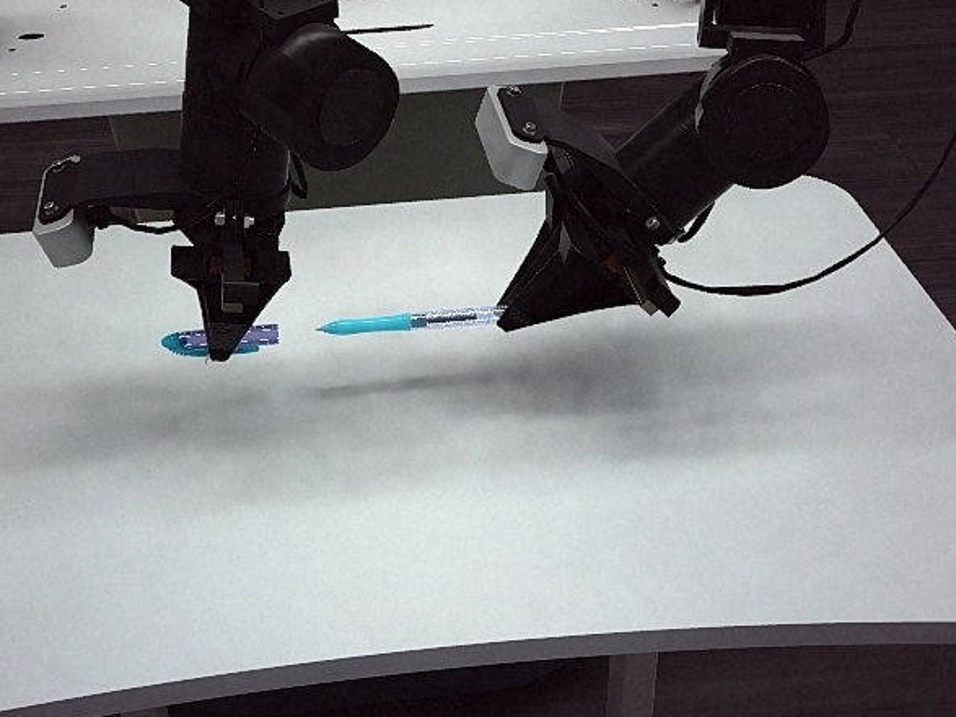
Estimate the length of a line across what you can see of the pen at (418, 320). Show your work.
Real size ≈ 10.8 cm
Edges: (316, 329), (502, 314)
Size in the image = sqrt((502 - 316)^2 + (329 - 314)^2) = 187 px
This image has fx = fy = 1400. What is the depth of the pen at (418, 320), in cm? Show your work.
Distance = focal length * real size / size in the image = 1400 * 10.8 / 187 = 80.9 cm
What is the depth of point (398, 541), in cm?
71.8
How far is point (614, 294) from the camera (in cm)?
79.4
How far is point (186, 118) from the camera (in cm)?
70.6
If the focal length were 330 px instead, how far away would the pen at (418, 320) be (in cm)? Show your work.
Distance = focal length * real size / size in the image = 330 * 10.8 / 187 = 19.1 cm
